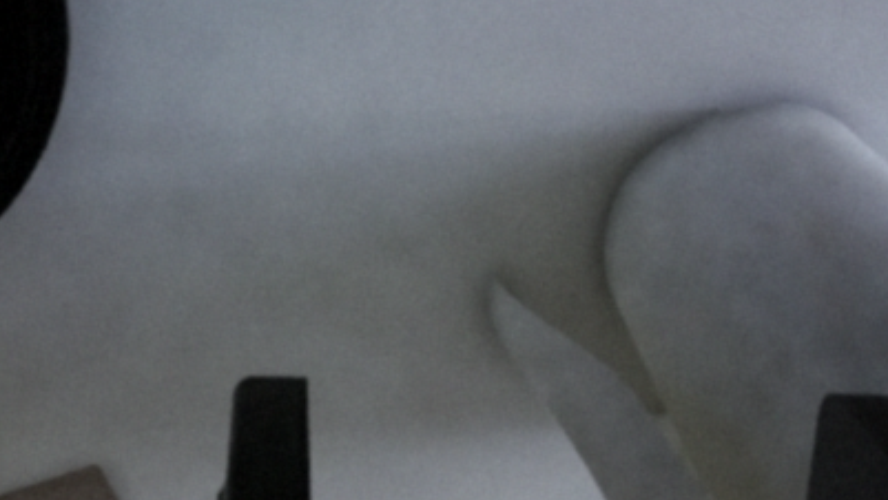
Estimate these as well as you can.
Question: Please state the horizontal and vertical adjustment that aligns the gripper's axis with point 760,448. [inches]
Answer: You'd move 3.2 in to the right and 3.2 in down.

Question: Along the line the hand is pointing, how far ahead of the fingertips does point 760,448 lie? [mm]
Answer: 184 mm forward.

